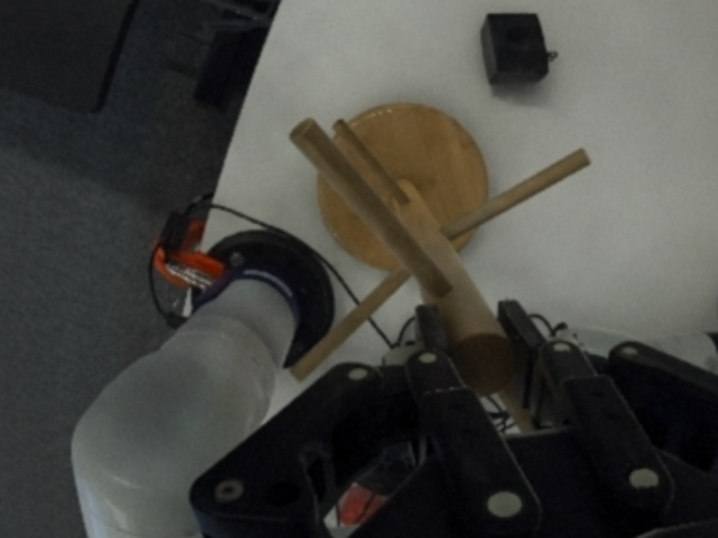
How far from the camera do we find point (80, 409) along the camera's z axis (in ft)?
4.901

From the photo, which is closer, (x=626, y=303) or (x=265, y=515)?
(x=265, y=515)

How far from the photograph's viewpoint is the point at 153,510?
0.200 meters

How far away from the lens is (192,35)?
112.5cm

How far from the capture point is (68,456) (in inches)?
61.77

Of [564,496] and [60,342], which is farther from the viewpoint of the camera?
[60,342]

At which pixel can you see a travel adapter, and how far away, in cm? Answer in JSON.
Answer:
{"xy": [525, 51], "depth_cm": 40.2}

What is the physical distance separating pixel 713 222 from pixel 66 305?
1.607 metres

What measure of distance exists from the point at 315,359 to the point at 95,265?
4.313 feet

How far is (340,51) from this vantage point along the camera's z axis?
1.507ft

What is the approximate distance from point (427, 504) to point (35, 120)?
1540mm

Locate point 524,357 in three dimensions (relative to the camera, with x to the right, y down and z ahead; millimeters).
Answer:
(47, 25, 136)

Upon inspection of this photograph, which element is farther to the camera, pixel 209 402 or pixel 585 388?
pixel 209 402

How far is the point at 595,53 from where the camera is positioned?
44.7 centimetres

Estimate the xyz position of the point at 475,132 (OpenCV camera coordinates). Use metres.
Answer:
(0.117, -0.137, 0.479)

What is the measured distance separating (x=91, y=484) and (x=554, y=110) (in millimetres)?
501

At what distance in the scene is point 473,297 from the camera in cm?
16.7

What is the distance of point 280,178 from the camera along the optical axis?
1.643 ft

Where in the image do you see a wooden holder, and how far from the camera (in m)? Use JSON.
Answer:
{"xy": [419, 168], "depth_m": 0.454}
